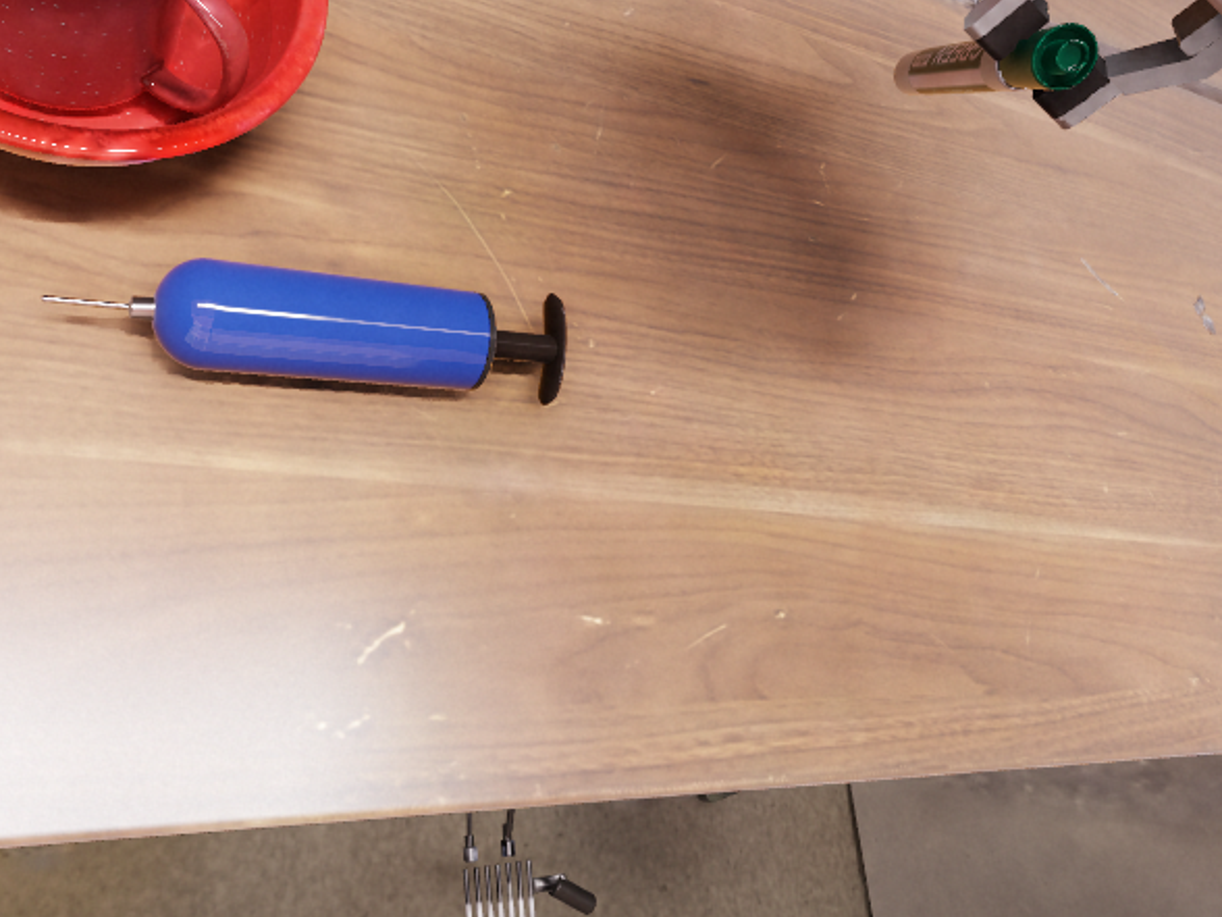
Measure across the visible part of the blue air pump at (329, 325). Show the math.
True size ≈ 14.8 cm
Edge pixels: (153, 308), (566, 350)
Size in the image = √((566 − 153)² + (350 − 308)²) = 415 px
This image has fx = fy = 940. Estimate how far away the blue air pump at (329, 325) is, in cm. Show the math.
Distance = focal length × true size / size in the image = 940 × 14.8 / 415 = 33.5 cm
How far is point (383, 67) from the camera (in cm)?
39.2
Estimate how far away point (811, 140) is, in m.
0.50
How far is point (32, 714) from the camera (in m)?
0.26
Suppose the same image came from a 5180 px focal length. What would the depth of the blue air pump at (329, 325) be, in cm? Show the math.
Distance = focal length × true size / size in the image = 5180 × 14.8 / 415 = 184.7 cm
